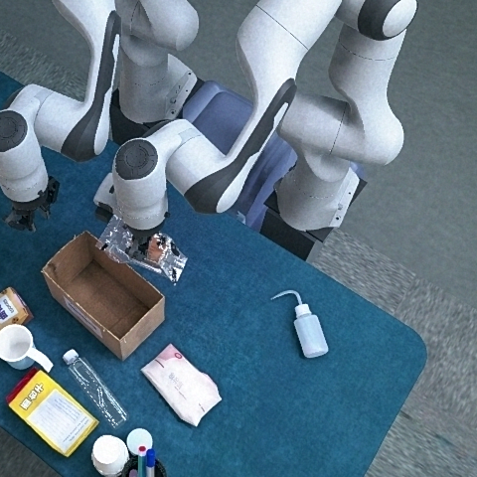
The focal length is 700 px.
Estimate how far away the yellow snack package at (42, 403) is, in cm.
149.8
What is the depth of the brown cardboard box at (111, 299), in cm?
155.2
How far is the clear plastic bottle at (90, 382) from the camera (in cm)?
149.3
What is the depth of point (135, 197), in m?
1.134
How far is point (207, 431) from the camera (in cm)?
148.8
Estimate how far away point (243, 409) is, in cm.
150.6
